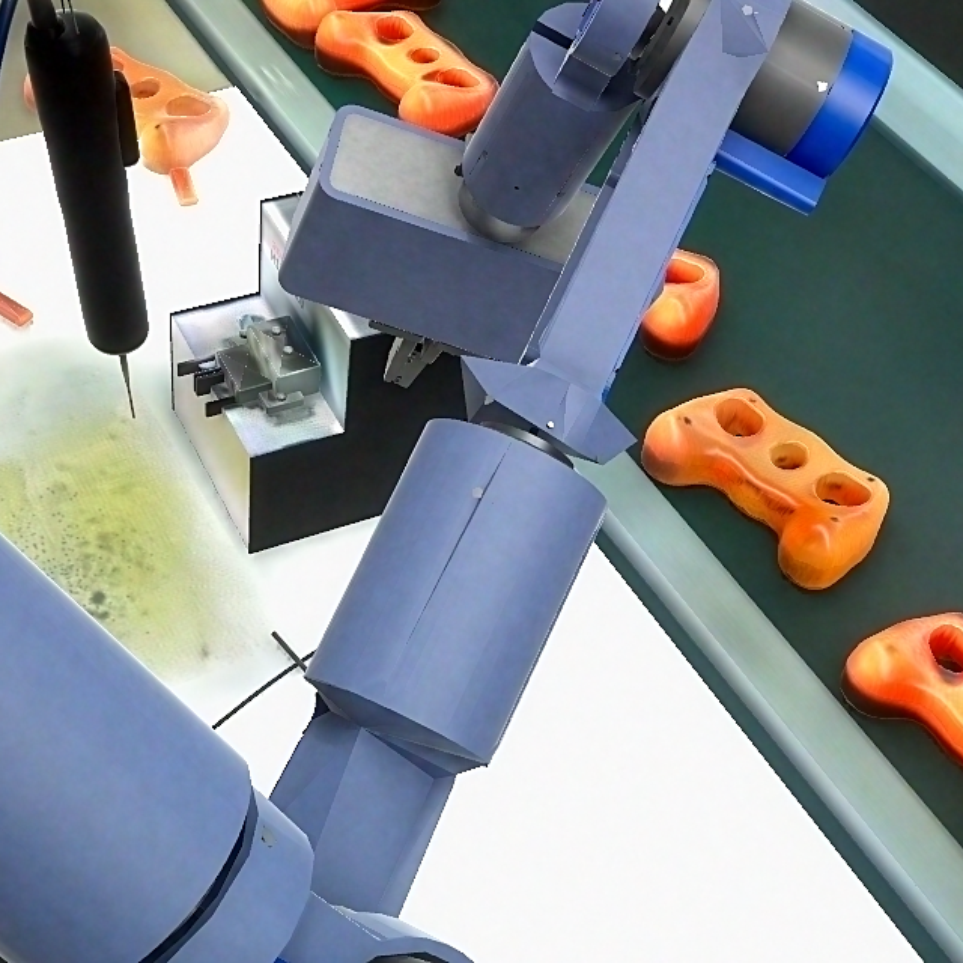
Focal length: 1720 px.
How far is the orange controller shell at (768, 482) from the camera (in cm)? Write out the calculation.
Actual size ≈ 14.0 cm
Edge pixels: (666, 412), (868, 552)
Apparent size = √((868 - 666)² + (552 - 412)²) = 246 px
Distance = focal length × actual size / apparent size = 1720 × 14.0 / 246 = 97.9 cm
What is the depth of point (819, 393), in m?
1.101
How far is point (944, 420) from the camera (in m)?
1.094
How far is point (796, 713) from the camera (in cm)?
91.9
